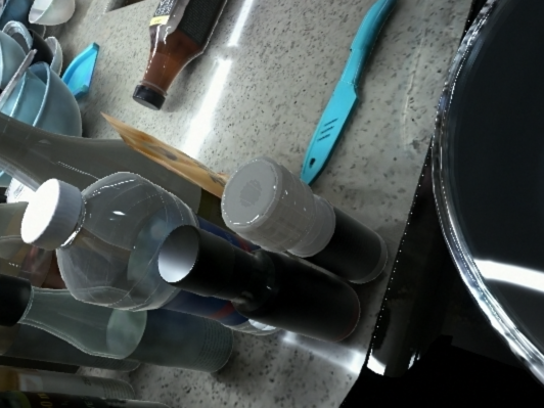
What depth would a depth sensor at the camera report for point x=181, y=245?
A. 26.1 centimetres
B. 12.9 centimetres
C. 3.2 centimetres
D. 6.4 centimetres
A.
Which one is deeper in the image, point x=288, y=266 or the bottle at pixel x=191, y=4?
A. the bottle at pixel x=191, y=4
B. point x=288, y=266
A.
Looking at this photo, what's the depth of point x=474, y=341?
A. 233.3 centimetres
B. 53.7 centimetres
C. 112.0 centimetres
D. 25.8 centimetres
D.
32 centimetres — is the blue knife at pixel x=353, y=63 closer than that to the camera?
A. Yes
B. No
B.
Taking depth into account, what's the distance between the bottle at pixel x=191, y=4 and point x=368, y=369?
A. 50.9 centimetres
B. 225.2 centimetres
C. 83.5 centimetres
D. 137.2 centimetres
A.
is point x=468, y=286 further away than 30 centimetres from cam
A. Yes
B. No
B.
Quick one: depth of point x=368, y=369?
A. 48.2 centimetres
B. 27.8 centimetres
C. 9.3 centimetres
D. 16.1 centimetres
B.
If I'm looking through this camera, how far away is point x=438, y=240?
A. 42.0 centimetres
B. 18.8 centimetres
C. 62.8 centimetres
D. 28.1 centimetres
D.
